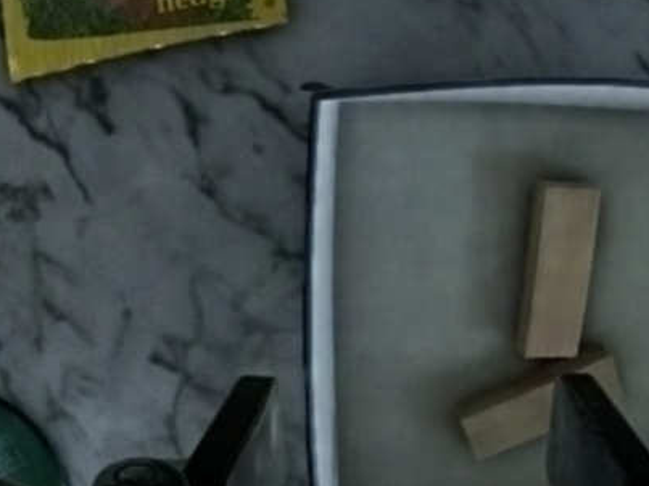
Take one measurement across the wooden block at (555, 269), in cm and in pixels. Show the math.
Actual span ~ 2.8 cm
Endpoints: (525, 266), (589, 273)
Apparent span = sqrt((589 - 525)**2 + (273 - 266)**2) = 64 px
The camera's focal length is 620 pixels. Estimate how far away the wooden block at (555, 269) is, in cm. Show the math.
Distance = focal length * actual span / apparent span = 620 * 2.8 / 64 = 27.1 cm
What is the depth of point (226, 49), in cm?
24.4
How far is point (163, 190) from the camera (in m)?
0.25
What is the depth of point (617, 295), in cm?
27.4
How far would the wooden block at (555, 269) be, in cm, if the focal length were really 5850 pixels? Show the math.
Distance = focal length * actual span / apparent span = 5850 * 2.8 / 64 = 255.9 cm
